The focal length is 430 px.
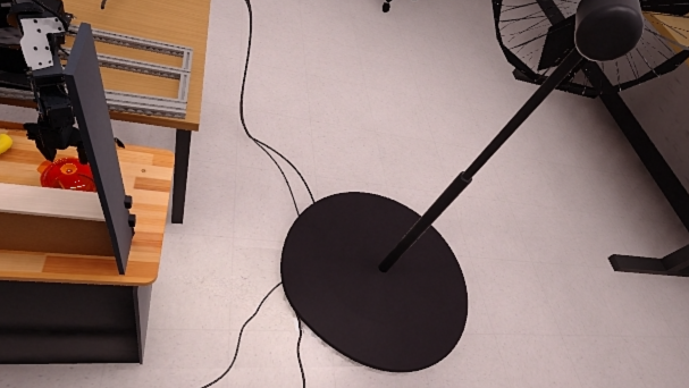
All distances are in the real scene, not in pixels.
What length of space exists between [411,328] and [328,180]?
63.1 cm

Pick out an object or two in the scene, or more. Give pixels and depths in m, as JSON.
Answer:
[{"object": "yellow banana", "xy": [1, 148], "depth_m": 0.725}]

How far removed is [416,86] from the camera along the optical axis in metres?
2.281

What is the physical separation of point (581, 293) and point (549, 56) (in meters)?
1.228

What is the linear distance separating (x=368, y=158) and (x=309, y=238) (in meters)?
0.535

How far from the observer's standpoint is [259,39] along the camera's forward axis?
206.2 cm

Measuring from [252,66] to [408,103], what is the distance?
77.5 centimetres

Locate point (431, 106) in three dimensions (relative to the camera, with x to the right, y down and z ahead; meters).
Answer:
(0.444, -0.449, 2.227)

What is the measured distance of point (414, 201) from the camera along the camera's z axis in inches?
70.08

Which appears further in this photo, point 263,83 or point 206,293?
point 263,83

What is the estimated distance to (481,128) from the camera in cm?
226.1

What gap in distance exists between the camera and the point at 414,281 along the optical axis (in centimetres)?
148.7

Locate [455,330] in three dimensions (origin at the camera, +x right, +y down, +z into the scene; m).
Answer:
(0.370, 0.457, 1.448)

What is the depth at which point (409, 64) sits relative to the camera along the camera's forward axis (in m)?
2.390

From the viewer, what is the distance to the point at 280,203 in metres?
1.539

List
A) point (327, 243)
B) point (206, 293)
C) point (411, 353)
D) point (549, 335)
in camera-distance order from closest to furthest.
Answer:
point (206, 293) < point (411, 353) < point (327, 243) < point (549, 335)

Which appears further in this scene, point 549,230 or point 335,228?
point 549,230

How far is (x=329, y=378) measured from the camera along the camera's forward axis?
4.056 feet
